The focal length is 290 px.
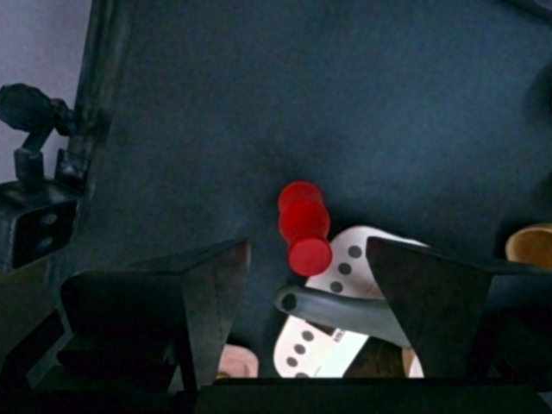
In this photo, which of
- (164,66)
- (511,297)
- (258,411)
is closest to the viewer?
(258,411)

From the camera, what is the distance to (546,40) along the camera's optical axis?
0.532 ft

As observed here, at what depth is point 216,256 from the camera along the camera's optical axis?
89 mm

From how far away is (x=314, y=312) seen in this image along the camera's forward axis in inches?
5.99

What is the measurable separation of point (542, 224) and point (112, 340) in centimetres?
24.8

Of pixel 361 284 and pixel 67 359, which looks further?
pixel 361 284

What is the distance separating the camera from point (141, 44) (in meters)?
0.165

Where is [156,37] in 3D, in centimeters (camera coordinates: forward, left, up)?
(16.5, 6.7, 9.6)

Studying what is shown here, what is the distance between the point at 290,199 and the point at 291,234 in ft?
0.108

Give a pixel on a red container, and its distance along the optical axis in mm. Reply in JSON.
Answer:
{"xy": [309, 246], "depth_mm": 130}

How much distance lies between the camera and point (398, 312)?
0.108 m

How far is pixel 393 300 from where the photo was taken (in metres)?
0.110

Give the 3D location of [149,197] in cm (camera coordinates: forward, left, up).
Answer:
(20.3, 8.8, 0.6)

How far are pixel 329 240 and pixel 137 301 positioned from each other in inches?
5.85

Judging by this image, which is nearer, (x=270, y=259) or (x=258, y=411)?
(x=258, y=411)

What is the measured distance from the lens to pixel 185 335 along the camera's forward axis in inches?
2.85

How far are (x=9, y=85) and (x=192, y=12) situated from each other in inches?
4.10

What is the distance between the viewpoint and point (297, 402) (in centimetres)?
3.9
